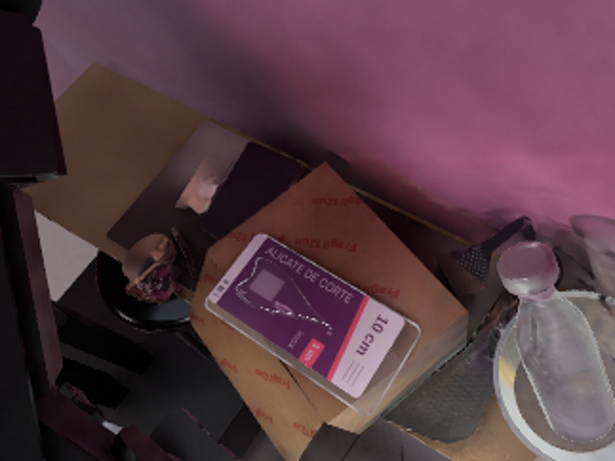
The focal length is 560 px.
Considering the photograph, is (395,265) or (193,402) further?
(193,402)

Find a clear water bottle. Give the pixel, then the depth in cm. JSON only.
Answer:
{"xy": [553, 357], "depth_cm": 46.5}

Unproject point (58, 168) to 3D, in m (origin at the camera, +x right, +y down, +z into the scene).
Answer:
(-0.125, -0.031, 0.296)

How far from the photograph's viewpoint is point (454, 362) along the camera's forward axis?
613 mm

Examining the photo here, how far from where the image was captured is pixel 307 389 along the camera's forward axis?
521 mm

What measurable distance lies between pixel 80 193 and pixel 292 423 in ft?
1.634

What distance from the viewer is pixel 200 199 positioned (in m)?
0.773

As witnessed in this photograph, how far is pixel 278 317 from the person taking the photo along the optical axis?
548mm

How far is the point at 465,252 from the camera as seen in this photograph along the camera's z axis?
563 mm

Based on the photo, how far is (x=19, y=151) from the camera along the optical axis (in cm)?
27.3

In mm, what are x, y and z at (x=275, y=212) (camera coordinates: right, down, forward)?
(-33, -20, 609)

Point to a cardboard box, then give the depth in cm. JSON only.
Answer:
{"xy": [343, 250], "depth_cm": 57.2}

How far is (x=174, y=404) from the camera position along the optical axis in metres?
1.368

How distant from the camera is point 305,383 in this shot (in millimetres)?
523

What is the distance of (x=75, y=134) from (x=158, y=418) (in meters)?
0.746

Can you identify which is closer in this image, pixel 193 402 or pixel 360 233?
pixel 360 233

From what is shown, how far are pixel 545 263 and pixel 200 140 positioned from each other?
0.560 metres

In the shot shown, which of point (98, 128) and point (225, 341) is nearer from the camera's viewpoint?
point (225, 341)

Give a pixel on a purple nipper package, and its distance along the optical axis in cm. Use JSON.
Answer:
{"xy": [332, 340], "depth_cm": 52.7}

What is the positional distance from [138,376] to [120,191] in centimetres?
72.8
